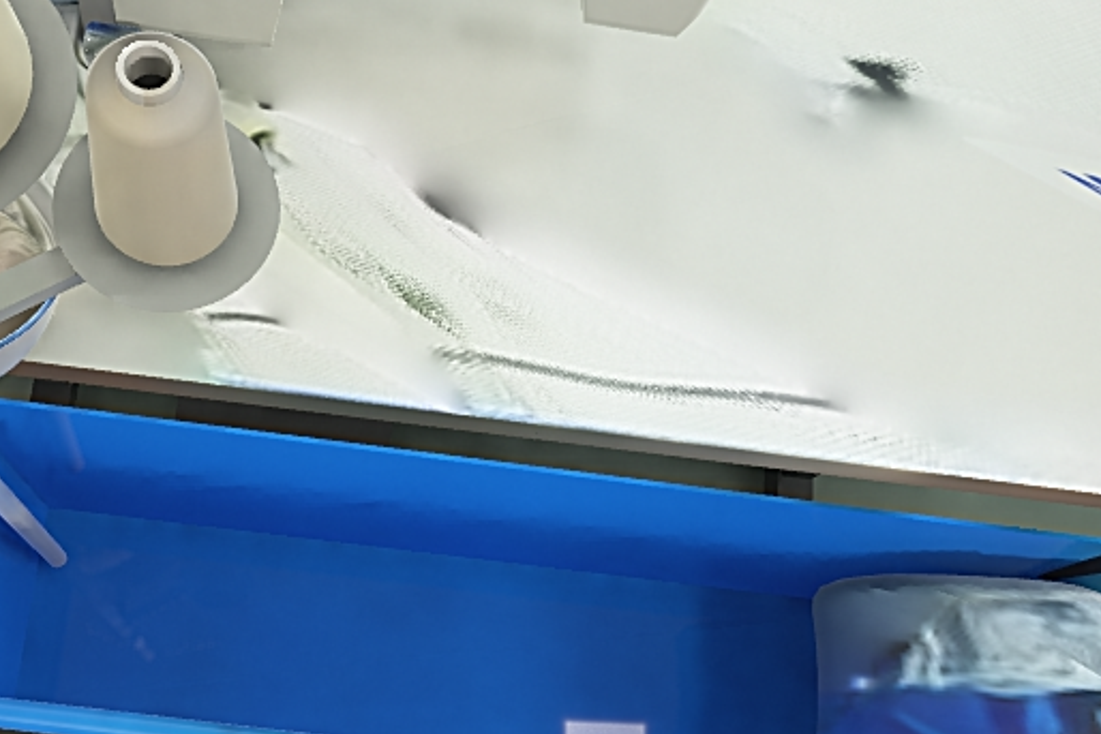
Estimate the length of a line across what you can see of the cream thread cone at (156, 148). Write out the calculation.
Physical size ≈ 6.2 cm
Edge pixels: (90, 155), (229, 141)
Size in the image = √((229 - 90)² + (155 - 141)²) = 140 px
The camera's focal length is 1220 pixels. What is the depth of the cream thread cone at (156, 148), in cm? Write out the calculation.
Depth = focal length · physical size / size in the image = 1220 · 6.2 / 140 = 54.0 cm
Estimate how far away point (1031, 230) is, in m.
1.023
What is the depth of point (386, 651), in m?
1.234
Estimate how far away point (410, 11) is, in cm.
100.9
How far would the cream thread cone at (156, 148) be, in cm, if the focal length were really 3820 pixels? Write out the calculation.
Depth = focal length · physical size / size in the image = 3820 · 6.2 / 140 = 169.2 cm
